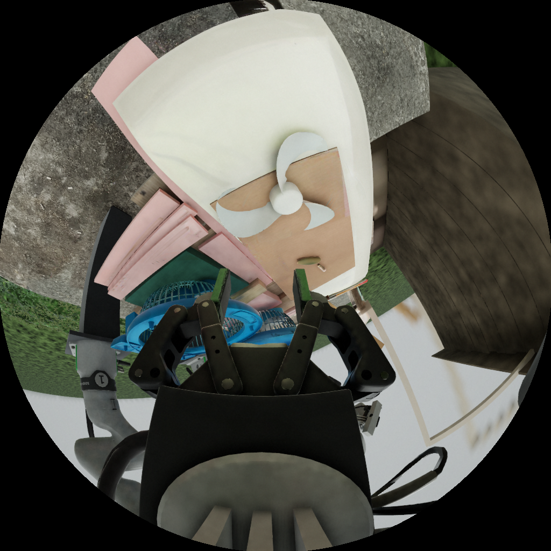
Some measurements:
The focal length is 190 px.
Input: how far away is the pink board located at 251,272 from the camera in this shot
A. 89 cm B. 43 cm
Output: B
Input: which is nearer, the curled cream sheet located at 233,83 or the pink slat located at 128,243
A. the curled cream sheet B. the pink slat
Output: A
Input: Compute the depth of point 299,350 in camera coordinates.
A. 13 cm B. 26 cm C. 9 cm D. 18 cm
Output: C
Input: Along the viewing direction, how far away is point 285,238?
A. 33 cm B. 23 cm
Output: A
Input: Distance to point 327,331 exceeds distance to point 381,380 by how much?
A. 3 cm B. 5 cm C. 1 cm
Output: B
Input: Estimate how far from the lens point 134,262 is.
A. 16 cm B. 29 cm
Output: B
Input: What's the depth to point 241,315?
A. 32 cm B. 51 cm
Output: A
